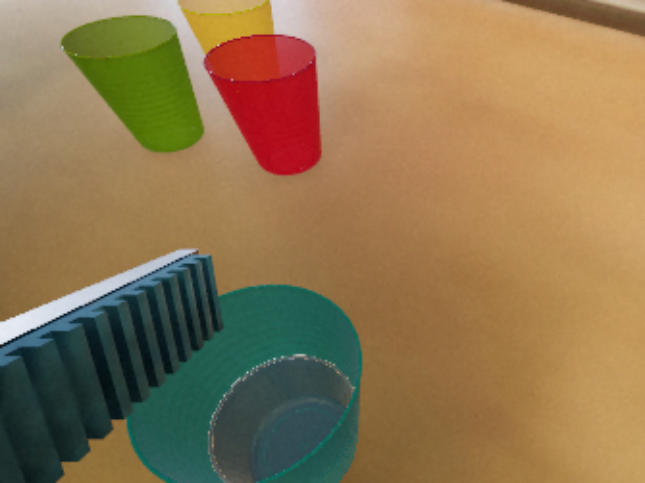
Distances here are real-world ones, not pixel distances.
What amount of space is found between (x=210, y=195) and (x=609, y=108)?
1.260 feet

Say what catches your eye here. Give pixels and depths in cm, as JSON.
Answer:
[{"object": "green plastic cup", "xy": [162, 102], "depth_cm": 37.3}]

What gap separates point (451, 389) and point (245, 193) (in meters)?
0.225

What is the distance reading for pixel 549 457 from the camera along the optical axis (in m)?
0.169

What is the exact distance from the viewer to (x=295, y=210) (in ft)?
1.087

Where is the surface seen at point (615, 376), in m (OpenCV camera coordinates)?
(0.164, 0.075, 0.186)

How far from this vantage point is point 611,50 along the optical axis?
0.450 meters

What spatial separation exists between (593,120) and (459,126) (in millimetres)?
136

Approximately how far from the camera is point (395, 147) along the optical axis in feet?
1.216

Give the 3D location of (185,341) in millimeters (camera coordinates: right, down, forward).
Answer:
(-22, 19, 82)

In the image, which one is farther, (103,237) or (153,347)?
(103,237)

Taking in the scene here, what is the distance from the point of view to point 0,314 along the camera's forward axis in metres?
0.307

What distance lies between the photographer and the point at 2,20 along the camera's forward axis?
2.198 feet

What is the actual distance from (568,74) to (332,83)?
0.265m

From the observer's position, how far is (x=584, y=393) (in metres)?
0.184

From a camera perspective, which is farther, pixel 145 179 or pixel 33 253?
pixel 145 179

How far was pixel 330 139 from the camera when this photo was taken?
1.289 ft
